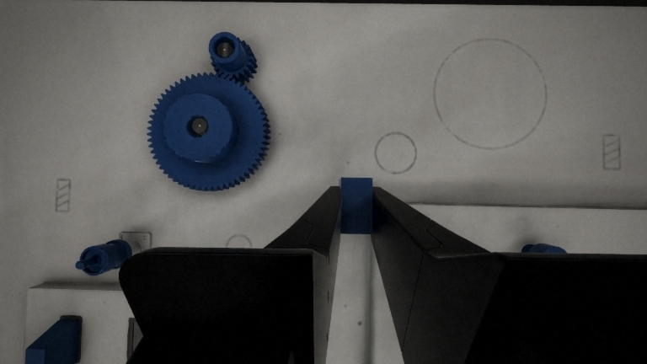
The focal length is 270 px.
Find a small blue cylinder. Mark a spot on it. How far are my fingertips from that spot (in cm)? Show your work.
Where the fingertips would meet: pixel (351, 198), depth: about 11.3 cm
Small blue cylinder: pixel (99, 256), depth: about 12.4 cm
Forward = object depth - fingertip depth = 12.4 - 11.3 = 1.1 cm
Right of the fingertips: about -11.4 cm
Down from the fingertips: about 2.7 cm
Straight-line distance = sqrt(forward^2 + right^2 + down^2) = sqrt(1.1^2 + (-11.4)^2 + 2.7^2) = 11.8 cm
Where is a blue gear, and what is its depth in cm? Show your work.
Position in the image: (238, 61)
Edges: (224, 75), (241, 41)
Size in the image = sqrt((241 - 224)^2 + (75 - 41)^2) = 38 px
Actual size: about 2.0 cm
Depth = focal length * actual size / size in the image = 270 * 2.0 / 38 = 14.2 cm
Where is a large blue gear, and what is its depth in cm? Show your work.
Position in the image: (227, 141)
Edges: (151, 131), (271, 131)
Size in the image = 271 - 151 = 120 px
Actual size: about 6.2 cm
Depth = focal length * actual size / size in the image = 270 * 6.2 / 120 = 13.9 cm
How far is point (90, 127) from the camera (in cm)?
15.3
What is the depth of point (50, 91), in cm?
15.4
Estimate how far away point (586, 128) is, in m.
0.149
